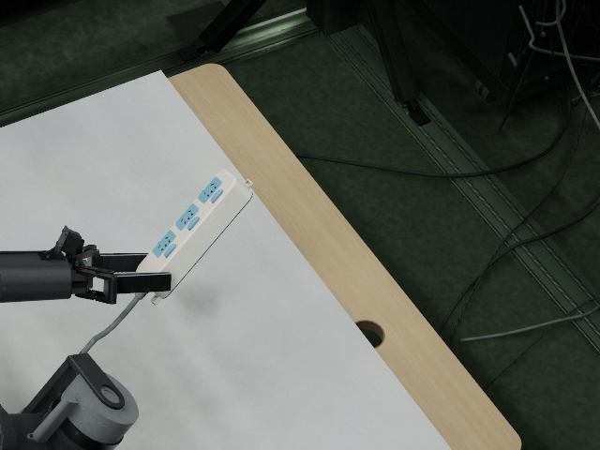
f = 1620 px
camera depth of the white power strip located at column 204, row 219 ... 186 cm
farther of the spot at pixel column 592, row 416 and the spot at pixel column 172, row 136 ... the spot at pixel column 592, row 416
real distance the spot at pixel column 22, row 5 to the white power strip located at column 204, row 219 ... 162 cm
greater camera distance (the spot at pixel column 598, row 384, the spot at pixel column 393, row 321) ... the spot at pixel column 598, row 384
